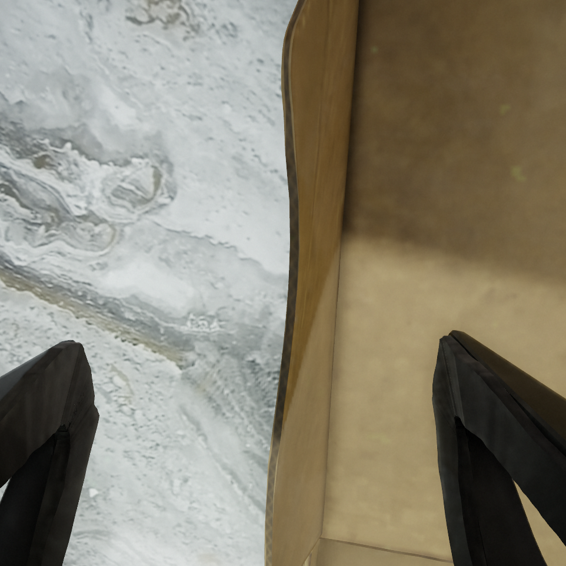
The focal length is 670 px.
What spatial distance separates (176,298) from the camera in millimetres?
242

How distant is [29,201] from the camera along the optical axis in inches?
9.83

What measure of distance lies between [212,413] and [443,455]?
0.150m

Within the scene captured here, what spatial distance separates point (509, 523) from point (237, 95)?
17.5 cm

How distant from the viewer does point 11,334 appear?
0.256 meters

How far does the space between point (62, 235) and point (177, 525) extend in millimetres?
117

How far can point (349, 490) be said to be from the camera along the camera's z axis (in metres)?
0.175

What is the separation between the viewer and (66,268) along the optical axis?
9.82 inches

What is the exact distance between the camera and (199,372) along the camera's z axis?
0.798 feet

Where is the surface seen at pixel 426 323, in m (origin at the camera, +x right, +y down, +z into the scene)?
(0.032, 0.009, 0.149)

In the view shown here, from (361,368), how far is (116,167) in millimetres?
131

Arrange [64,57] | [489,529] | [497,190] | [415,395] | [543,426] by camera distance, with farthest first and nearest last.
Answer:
[64,57] > [415,395] > [497,190] > [489,529] > [543,426]

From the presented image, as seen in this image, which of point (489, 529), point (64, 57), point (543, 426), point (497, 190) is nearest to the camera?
point (543, 426)

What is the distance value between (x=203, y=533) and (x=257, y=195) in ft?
0.418

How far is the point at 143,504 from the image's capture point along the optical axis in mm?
253

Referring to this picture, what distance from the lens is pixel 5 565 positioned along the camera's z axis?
0.091 metres

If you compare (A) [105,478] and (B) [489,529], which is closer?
(B) [489,529]

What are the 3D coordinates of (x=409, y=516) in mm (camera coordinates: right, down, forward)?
(33, 62, 175)

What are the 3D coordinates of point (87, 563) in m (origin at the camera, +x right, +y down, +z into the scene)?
(-0.076, 0.110, 0.260)

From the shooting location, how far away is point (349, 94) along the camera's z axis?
0.419 feet

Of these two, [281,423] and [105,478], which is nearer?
[281,423]

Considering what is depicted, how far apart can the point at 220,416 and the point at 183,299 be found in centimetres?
4.5
